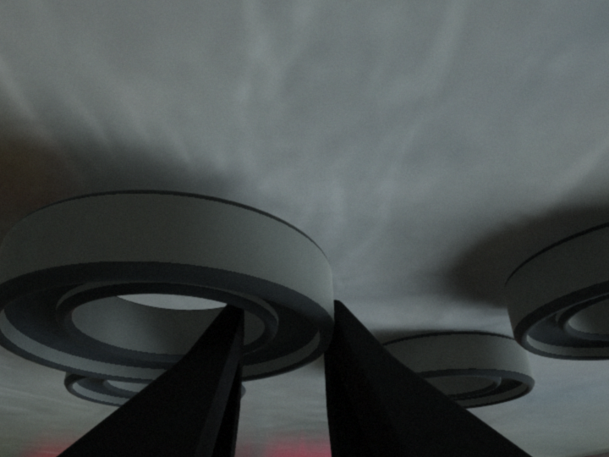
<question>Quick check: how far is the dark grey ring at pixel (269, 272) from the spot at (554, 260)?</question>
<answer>8.3 centimetres.</answer>
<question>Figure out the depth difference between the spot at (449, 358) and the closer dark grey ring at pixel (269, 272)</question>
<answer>9.8 centimetres.</answer>
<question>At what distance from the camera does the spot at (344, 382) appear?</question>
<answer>9.3 centimetres.</answer>
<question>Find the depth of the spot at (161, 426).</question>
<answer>6.1 centimetres.</answer>
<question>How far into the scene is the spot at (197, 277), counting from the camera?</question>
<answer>7.8 centimetres.</answer>
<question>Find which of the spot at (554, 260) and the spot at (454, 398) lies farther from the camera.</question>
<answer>The spot at (454, 398).</answer>
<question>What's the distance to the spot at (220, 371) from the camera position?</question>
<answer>7.7 centimetres.</answer>
